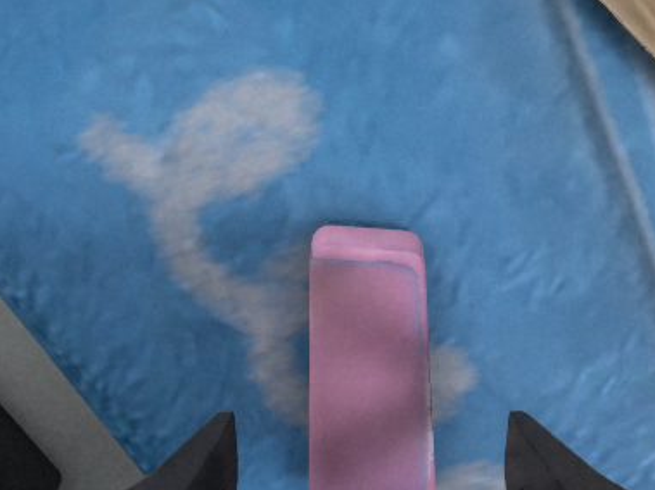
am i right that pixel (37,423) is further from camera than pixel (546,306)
Yes.
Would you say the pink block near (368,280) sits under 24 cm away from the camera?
Yes.
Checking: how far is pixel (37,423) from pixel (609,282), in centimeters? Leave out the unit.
56.2
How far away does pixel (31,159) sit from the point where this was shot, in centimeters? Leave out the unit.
17.6
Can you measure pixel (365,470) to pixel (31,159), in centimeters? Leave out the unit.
9.3
